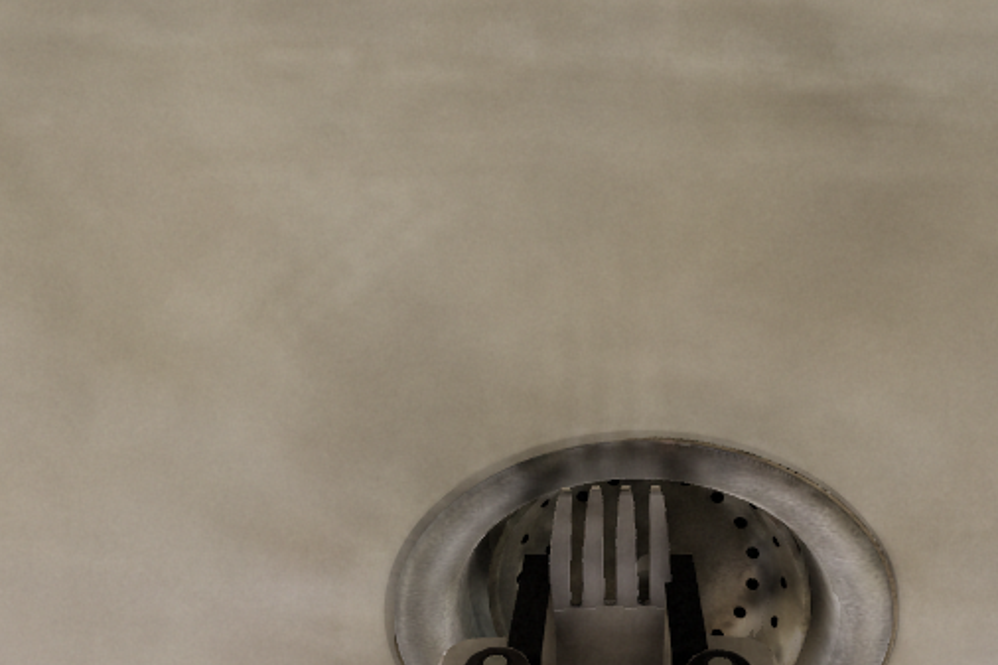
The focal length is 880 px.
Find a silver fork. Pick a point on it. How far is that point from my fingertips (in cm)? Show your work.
Where the fingertips would meet: at (611, 598), depth ≈ 19.6 cm
Silver fork: at (612, 646), depth ≈ 18.9 cm
Forward = object depth − fingertip depth = 18.9 − 19.6 = -0.7 cm
Right of the fingertips ≈ 0.0 cm
Down from the fingertips ≈ 0.9 cm
Straight-line distance = √(forward² + right² + down²) = √((-0.7)² + 0.0² + 0.9²) = 1.1 cm
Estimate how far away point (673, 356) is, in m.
0.160
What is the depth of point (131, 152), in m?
0.138
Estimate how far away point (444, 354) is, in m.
0.159
